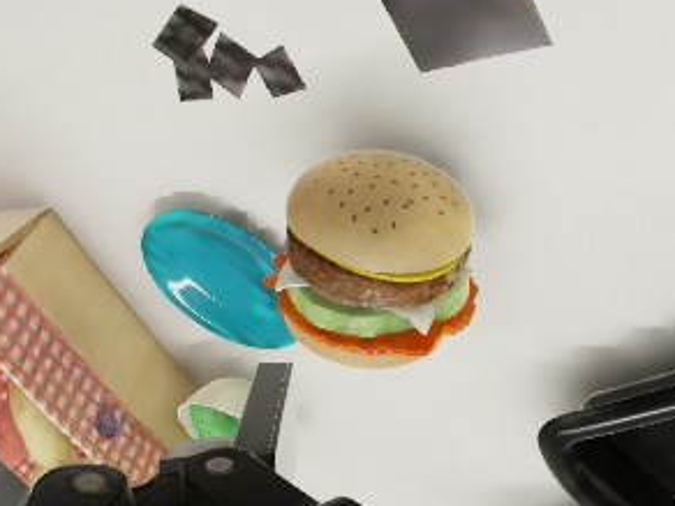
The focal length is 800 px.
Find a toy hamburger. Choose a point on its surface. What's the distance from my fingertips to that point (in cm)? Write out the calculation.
Where the fingertips would meet: pixel (497, 378), depth ~ 16.8 cm
Toy hamburger: pixel (373, 250), depth ~ 25.8 cm
Ahead = object depth - fingertip depth = 25.8 - 16.8 = 9.0 cm
Right of the fingertips ~ -2.5 cm
Down from the fingertips ~ -2.4 cm
Distance = sqrt(ahead**2 + right**2 + down**2) = sqrt(9.0**2 + (-2.5)**2 + (-2.4)**2) = 9.6 cm
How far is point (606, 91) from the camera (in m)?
0.250
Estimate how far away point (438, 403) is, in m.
0.428
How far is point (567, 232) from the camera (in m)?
0.301
